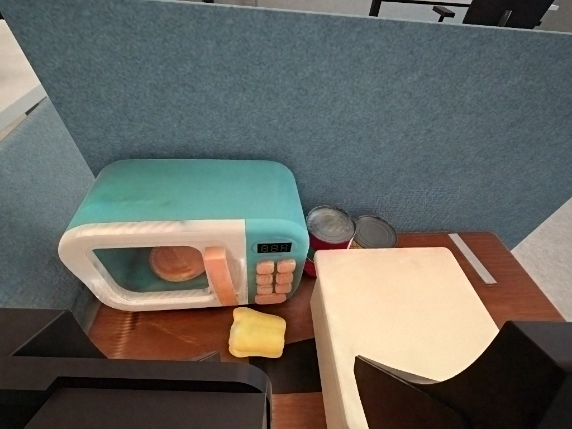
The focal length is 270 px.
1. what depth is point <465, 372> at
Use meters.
0.061 meters.
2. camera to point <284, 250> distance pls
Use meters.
0.251 meters.
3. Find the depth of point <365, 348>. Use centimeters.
21.1 centimeters.
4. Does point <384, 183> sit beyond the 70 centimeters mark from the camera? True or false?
False.
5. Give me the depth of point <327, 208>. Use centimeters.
35.3 centimeters.
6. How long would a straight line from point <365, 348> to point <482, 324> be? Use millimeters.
110 millimeters.
